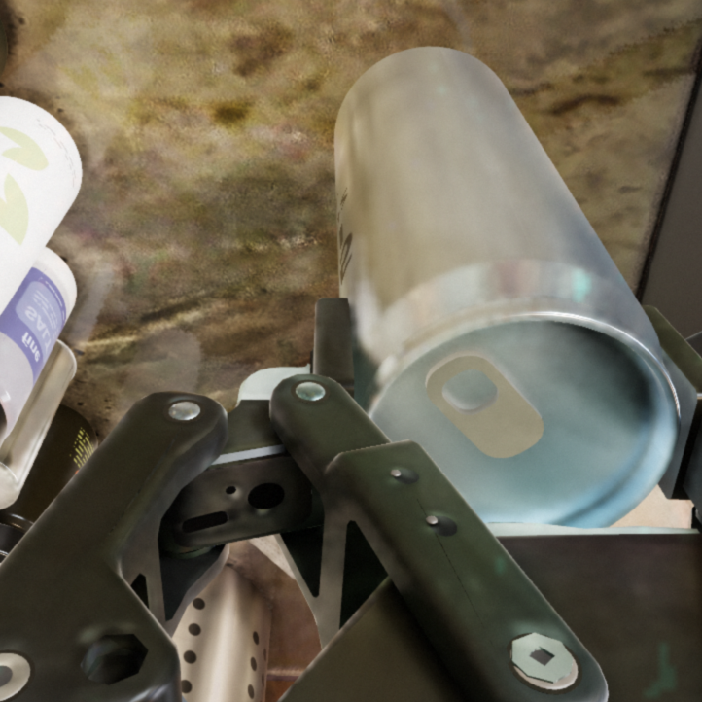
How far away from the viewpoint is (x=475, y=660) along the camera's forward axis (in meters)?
0.075

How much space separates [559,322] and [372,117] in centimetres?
10.3

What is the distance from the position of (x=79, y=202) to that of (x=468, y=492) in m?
0.232

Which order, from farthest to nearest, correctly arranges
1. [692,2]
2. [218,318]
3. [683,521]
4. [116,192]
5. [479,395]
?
1. [683,521]
2. [218,318]
3. [116,192]
4. [692,2]
5. [479,395]

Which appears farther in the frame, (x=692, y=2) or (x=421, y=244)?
(x=692, y=2)

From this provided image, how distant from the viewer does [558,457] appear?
0.146 m

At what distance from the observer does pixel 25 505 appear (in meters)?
0.328

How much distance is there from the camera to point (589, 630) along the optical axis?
8.6cm

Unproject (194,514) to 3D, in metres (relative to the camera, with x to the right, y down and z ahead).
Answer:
(-0.023, 0.024, 0.118)

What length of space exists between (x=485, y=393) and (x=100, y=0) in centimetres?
22.1

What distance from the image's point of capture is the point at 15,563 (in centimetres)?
8.7

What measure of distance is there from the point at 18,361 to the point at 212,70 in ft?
0.411

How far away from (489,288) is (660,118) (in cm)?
21.5

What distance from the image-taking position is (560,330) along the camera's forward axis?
131 millimetres

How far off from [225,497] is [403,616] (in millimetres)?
41

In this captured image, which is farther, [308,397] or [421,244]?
[421,244]

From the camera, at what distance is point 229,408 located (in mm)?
385

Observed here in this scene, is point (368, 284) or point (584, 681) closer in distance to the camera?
point (584, 681)

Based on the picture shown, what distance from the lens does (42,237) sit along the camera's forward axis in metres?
0.267

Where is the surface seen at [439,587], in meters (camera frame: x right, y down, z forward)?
(0.009, 0.023, 0.081)

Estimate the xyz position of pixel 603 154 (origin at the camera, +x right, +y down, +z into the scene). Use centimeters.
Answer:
(9.7, -7.6, 31.5)

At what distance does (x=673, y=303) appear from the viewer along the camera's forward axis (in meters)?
0.351

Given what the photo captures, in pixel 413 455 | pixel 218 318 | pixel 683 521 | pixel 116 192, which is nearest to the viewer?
pixel 413 455
